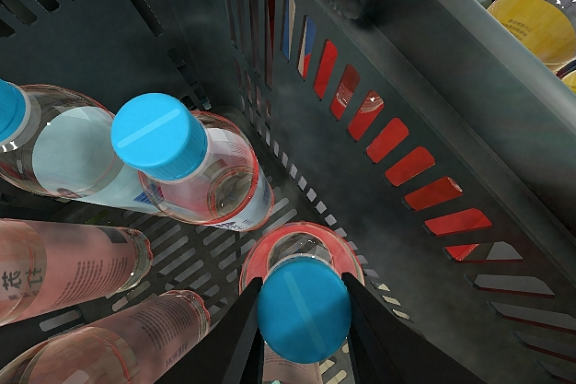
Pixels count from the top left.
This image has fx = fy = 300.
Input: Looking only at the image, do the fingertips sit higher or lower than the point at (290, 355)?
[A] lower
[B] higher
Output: B
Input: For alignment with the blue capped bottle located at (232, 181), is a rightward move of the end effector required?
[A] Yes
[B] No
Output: B
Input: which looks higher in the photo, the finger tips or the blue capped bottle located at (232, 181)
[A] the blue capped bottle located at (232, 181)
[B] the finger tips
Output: A
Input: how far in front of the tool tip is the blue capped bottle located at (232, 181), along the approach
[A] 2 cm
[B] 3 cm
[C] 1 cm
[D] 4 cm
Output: D
